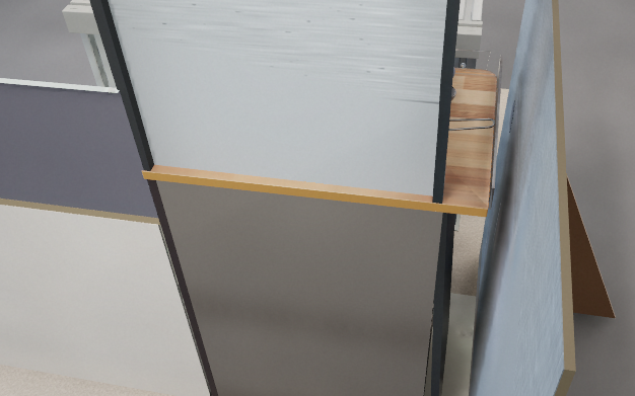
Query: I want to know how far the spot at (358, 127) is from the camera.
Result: I'd estimate 69.6 cm.
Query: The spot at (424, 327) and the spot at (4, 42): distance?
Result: It comes to 171.4 cm.
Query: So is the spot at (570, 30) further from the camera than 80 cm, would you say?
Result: Yes.
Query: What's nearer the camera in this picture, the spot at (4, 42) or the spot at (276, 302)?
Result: That's the spot at (276, 302).
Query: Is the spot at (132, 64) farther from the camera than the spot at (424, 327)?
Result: No.
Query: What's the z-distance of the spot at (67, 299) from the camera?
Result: Its depth is about 102.1 cm.
